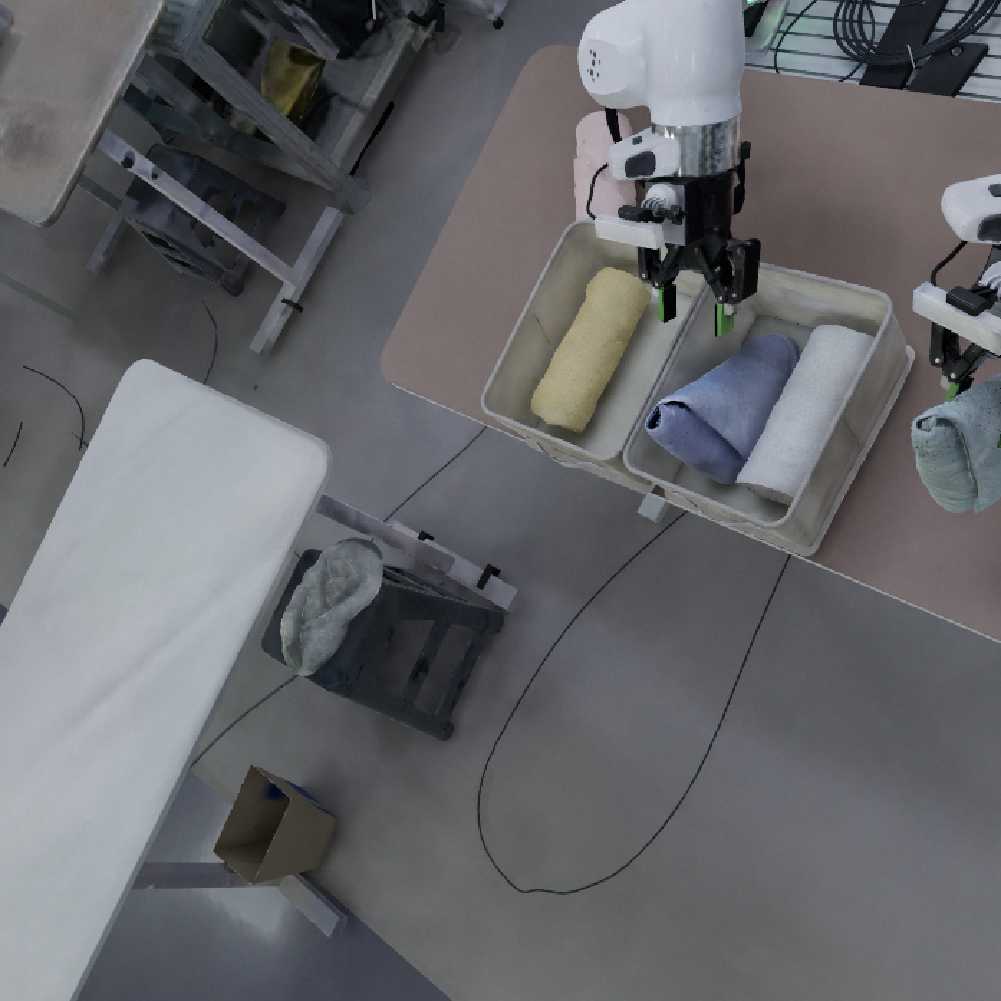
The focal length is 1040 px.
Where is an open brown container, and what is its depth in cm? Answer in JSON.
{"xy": [280, 830], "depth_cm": 233.7}
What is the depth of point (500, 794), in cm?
235.6
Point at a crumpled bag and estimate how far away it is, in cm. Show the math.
Pixel: (322, 609)
Edges: (285, 660), (371, 541)
Span in the image = √((371 - 285)² + (660 - 541)²) = 147 px
Physical span ≈ 30.9 cm
Depth = focal length · physical span / span in the image = 1040 · 30.9 / 147 = 218.6 cm
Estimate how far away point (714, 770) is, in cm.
212.7
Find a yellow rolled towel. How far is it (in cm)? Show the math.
Pixel: (618, 306)
Edges: (552, 425), (628, 273)
Span in the image = √((628 - 552)² + (425 - 273)²) = 170 px
Physical span ≈ 22.3 cm
Depth = focal length · physical span / span in the image = 1040 · 22.3 / 170 = 136.4 cm
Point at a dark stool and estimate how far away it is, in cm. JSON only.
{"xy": [405, 605], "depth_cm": 219.9}
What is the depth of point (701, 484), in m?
1.333
